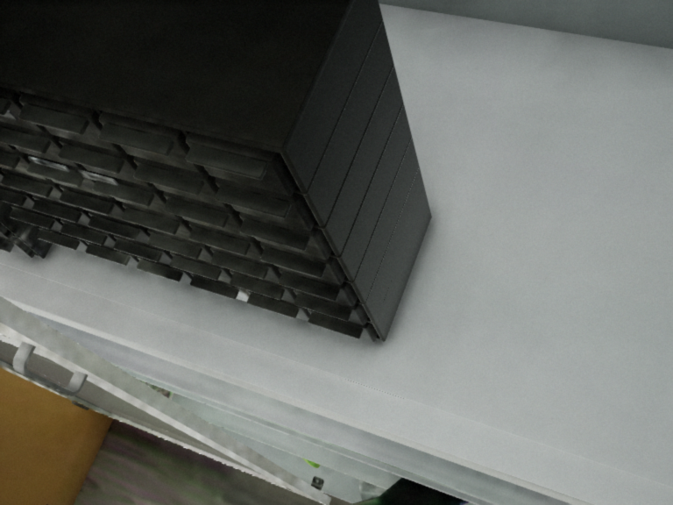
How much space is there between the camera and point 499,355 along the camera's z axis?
0.648m

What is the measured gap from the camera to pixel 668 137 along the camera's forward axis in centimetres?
69.5

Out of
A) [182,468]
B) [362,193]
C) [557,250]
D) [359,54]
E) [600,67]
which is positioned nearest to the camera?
[359,54]

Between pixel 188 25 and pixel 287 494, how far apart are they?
153.5cm

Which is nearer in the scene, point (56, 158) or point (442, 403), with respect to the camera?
point (56, 158)

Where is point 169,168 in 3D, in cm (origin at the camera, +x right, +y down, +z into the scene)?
(-9.8, -4.9, 46.9)

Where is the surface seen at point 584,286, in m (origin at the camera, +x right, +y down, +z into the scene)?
(0.203, 0.028, 0.656)

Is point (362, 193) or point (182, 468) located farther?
point (182, 468)

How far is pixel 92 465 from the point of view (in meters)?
1.953

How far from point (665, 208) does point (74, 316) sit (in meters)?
0.538

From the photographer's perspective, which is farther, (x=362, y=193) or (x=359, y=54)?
(x=362, y=193)

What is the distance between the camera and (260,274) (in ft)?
1.893

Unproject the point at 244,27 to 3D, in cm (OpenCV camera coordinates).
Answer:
(-5.0, -12.2, 43.2)

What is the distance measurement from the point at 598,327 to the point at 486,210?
13.9 centimetres

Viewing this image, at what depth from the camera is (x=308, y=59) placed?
1.356 ft

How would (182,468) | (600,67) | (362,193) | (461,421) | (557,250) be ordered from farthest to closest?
(182,468) > (600,67) > (557,250) > (461,421) > (362,193)

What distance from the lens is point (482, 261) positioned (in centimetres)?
68.5

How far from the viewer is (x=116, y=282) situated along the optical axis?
75.8 centimetres

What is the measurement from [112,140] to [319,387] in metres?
0.313

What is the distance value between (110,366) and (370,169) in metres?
0.400

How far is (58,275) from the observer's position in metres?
0.776

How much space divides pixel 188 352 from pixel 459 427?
247 mm

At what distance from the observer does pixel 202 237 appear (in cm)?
55.0
